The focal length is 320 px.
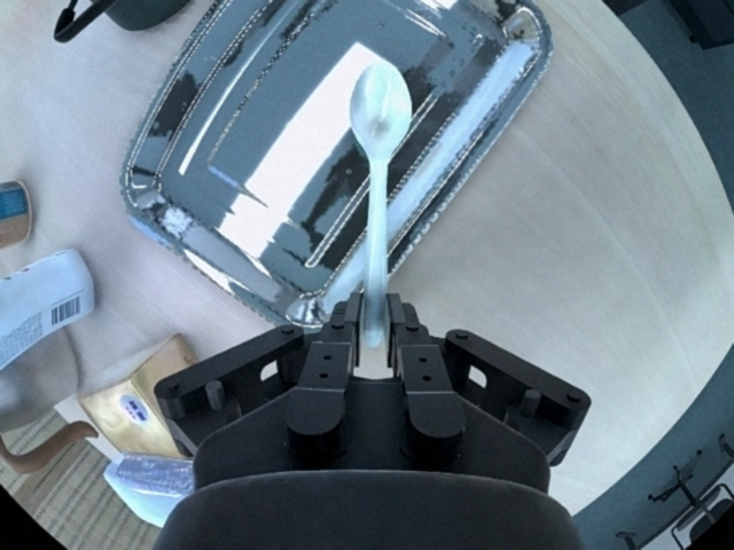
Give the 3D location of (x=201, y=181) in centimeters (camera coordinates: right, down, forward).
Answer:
(-10.4, -5.9, 17.5)

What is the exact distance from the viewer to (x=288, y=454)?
5.9 centimetres

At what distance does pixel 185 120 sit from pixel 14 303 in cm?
17.4

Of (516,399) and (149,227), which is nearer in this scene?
(516,399)

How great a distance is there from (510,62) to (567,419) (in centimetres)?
18.1

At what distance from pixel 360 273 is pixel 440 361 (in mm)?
97

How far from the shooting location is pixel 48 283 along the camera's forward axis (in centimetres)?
14.9

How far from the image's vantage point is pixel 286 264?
0.189 metres

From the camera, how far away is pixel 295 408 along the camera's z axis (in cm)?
6.3

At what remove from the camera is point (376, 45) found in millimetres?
149

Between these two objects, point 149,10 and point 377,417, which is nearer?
point 377,417

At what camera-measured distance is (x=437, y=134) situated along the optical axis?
16.4 centimetres

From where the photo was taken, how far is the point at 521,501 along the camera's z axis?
2.7 centimetres

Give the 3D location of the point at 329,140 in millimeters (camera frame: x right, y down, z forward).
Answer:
(-21, -76, 167)

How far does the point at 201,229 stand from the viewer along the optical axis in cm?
17.9

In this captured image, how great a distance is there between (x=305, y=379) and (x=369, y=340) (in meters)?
0.091

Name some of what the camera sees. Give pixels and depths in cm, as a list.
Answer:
- white spoon (375, 132): 15.0 cm
- white bottle (31, 313): 12.9 cm

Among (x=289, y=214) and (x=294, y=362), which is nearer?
(x=294, y=362)
